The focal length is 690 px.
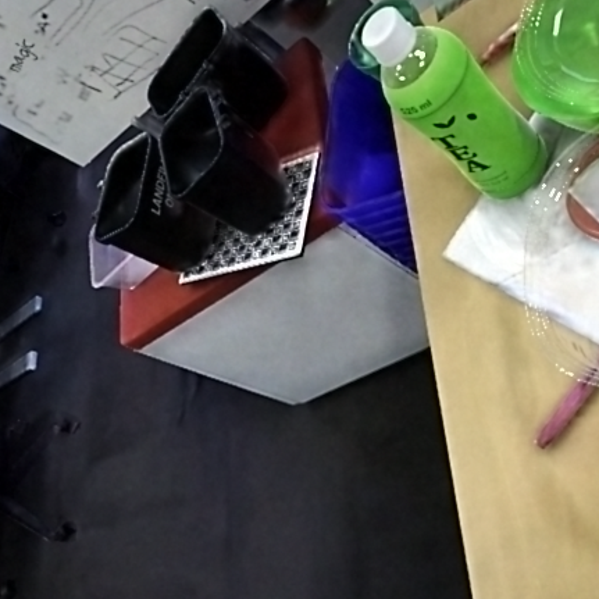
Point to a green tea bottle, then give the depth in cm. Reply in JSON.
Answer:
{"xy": [434, 95], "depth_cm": 51.9}

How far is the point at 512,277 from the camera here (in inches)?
23.69

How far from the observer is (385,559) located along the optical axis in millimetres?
1433

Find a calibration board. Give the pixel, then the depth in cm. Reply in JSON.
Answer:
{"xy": [220, 263], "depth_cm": 120.3}

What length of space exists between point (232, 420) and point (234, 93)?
985 millimetres

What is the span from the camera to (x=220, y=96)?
1.075 m

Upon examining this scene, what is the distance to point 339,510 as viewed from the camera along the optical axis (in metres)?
1.560

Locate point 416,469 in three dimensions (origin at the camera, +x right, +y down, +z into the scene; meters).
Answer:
(0.251, 0.366, 1.463)

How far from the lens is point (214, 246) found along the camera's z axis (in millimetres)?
1234

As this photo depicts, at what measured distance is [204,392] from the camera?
2.042 meters

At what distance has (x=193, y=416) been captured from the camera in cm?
204.0

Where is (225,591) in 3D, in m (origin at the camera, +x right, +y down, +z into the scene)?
(-0.191, 0.748, 1.711)

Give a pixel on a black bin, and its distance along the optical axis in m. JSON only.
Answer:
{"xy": [196, 146], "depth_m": 1.195}

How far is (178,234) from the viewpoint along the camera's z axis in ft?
3.861
